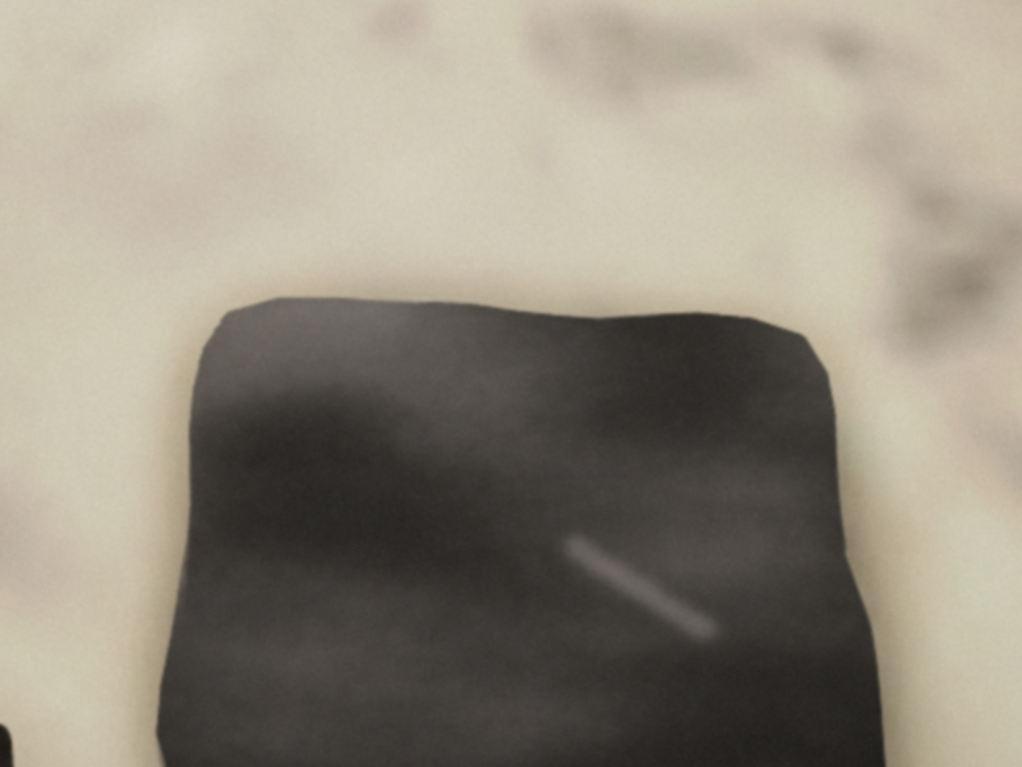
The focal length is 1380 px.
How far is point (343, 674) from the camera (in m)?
0.140
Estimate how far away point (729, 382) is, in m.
0.155
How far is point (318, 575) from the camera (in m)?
0.146
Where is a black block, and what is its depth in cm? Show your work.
Pixel: (382, 514)
Opposite edges: (181, 567), (852, 567)
Span in pixels = 852 - 181 = 671 px
True span ≈ 7.1 cm
Depth = focal length · true span / span in pixels = 1380 · 7.1 / 671 = 14.6 cm
